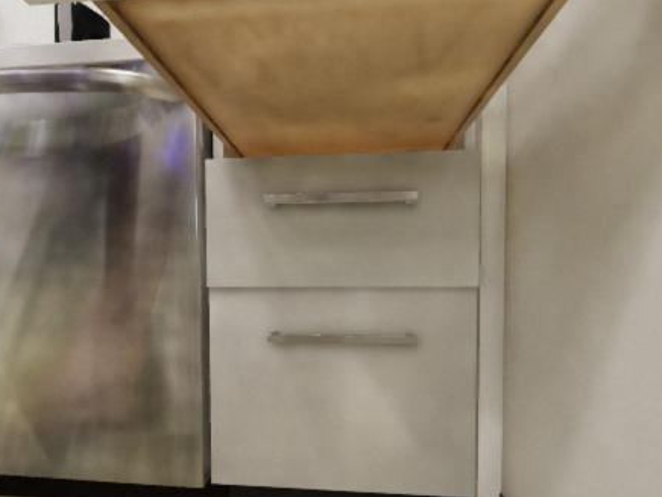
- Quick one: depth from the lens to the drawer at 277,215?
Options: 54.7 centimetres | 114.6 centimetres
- 54.7 centimetres
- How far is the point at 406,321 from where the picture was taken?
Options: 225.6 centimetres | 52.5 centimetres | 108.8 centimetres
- 52.5 centimetres
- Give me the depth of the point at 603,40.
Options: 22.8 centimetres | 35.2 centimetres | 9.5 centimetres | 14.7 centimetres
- 35.2 centimetres
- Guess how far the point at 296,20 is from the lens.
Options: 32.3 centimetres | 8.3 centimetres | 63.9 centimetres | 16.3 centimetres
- 32.3 centimetres
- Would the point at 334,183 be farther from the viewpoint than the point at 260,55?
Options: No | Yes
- Yes
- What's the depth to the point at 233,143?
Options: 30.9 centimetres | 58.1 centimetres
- 58.1 centimetres
